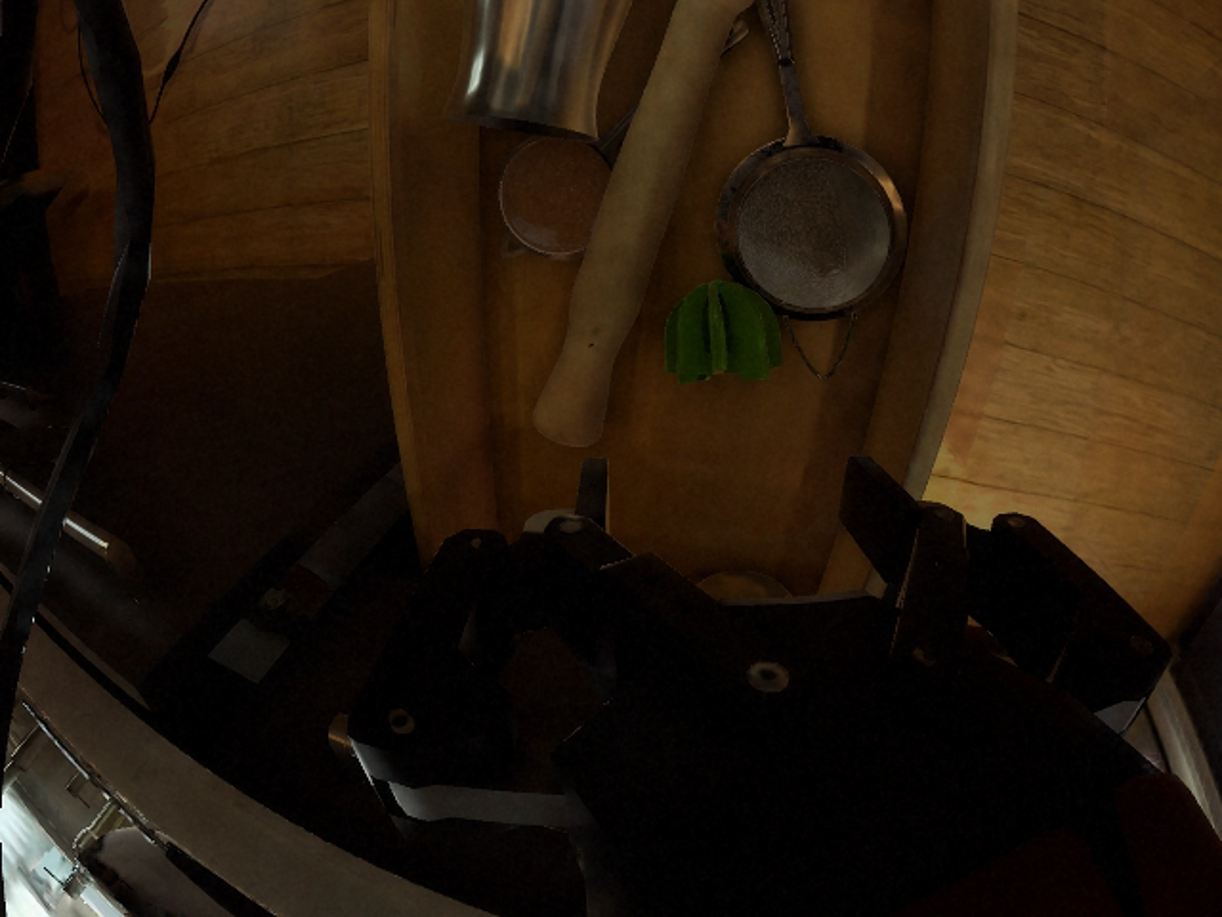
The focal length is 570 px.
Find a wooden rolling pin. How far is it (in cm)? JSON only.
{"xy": [585, 398], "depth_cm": 31.0}
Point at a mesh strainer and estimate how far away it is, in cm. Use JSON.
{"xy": [806, 256], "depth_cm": 21.7}
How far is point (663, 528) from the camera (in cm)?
38.7
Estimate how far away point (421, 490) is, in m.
0.306
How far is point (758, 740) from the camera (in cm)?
6.8
